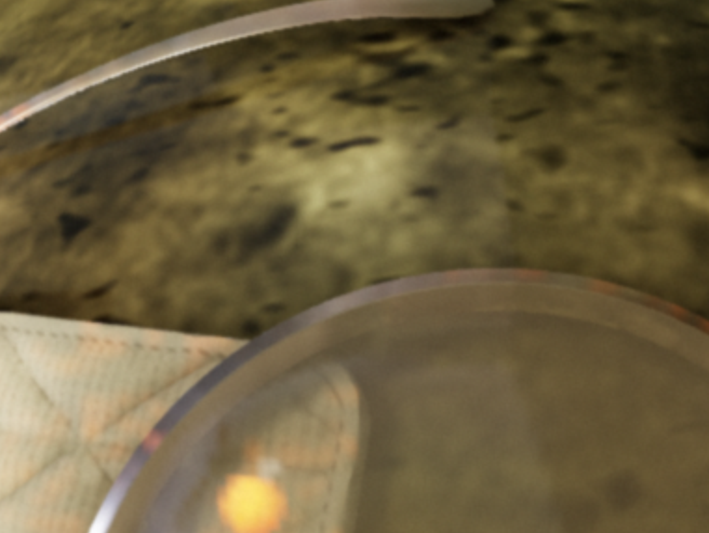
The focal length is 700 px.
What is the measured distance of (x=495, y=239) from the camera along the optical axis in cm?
18.3

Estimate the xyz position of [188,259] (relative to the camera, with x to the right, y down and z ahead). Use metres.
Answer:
(-0.047, -0.002, 0.196)

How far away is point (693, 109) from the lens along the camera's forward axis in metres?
0.197

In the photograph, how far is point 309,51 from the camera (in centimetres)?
23.2

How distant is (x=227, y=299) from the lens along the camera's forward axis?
0.187 meters

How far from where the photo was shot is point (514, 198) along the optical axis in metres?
0.188

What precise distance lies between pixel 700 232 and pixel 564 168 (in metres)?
0.042

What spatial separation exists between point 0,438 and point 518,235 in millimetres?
149

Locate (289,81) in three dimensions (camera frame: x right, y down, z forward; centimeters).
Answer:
(-2.2, -6.1, 22.6)

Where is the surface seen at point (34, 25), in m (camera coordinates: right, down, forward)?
(-0.142, -0.106, 0.276)

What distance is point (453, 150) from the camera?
20.0 cm

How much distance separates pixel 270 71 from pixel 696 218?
143 millimetres

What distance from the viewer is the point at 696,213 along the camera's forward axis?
0.177 m

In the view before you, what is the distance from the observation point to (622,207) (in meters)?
0.182

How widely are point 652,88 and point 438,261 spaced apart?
93 mm

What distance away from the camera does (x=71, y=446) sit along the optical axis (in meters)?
0.165

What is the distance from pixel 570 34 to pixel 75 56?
0.606ft
